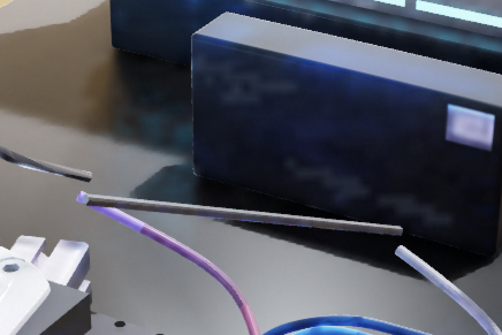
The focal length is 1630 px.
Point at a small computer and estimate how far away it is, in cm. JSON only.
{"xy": [394, 120], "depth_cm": 97.0}
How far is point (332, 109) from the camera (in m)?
0.988
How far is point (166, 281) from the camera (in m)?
0.963
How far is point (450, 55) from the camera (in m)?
1.099
